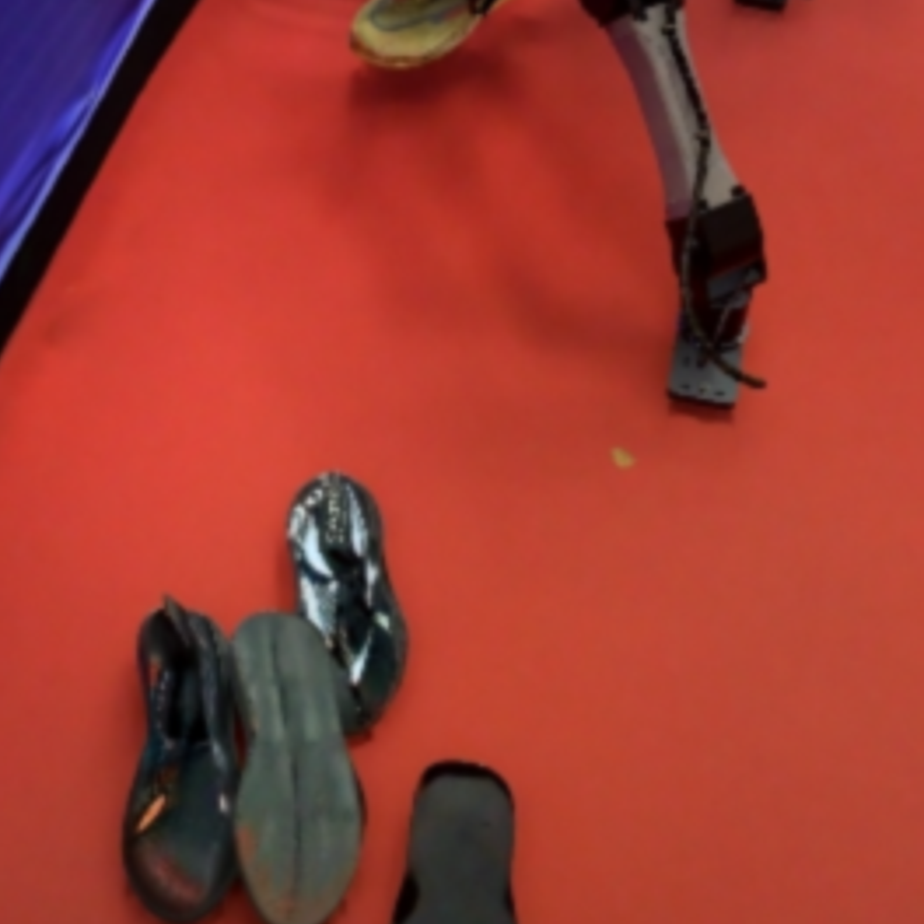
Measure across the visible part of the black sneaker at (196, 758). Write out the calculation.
Actual size ≈ 7.4 cm
Opposite edges: (140, 756), (237, 760)
Size in pixels = √((237 − 140)² + (760 − 756)²) = 97 px
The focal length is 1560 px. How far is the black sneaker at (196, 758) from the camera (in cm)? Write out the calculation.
Distance from the camera = focal length × actual size ÷ size in pixels = 1560 × 7.4 ÷ 97 = 119.0 cm
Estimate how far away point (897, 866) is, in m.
1.27
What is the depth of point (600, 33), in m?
1.95
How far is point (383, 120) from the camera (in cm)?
179.3
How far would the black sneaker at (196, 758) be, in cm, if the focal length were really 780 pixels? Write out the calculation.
Distance from the camera = focal length × actual size ÷ size in pixels = 780 × 7.4 ÷ 97 = 59.5 cm
